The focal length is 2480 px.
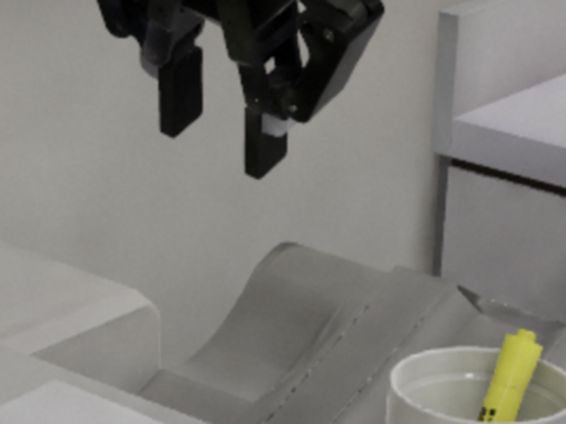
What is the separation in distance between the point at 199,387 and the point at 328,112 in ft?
2.437

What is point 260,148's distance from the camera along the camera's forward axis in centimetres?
101.5

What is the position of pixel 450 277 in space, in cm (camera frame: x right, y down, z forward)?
(16.3, 6.3, 240.9)

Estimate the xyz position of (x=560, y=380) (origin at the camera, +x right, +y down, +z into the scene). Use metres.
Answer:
(0.131, 0.080, 1.172)

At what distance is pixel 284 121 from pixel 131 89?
1.008 metres

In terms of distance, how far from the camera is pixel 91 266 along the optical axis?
2009 millimetres

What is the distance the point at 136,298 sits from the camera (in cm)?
153.6

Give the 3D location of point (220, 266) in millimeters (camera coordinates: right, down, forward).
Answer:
(-54, 48, 2155)

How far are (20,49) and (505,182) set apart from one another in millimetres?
628

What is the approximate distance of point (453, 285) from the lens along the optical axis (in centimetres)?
154.6

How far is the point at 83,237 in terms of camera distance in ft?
6.533

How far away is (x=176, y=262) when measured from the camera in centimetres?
210.1

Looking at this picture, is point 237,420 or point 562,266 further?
point 562,266

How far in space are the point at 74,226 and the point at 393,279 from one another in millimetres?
481

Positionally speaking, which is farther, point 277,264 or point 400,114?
point 400,114

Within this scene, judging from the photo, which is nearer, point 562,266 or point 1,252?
point 1,252

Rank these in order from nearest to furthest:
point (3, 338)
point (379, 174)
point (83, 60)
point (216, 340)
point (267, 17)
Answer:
1. point (267, 17)
2. point (3, 338)
3. point (216, 340)
4. point (83, 60)
5. point (379, 174)

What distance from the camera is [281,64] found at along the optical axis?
100.6 centimetres

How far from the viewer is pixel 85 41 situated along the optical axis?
76.18 inches

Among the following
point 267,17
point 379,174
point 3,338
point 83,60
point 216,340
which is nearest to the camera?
point 267,17

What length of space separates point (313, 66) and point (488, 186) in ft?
4.614

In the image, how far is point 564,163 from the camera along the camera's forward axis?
2.299 meters

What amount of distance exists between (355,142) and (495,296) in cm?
22.3
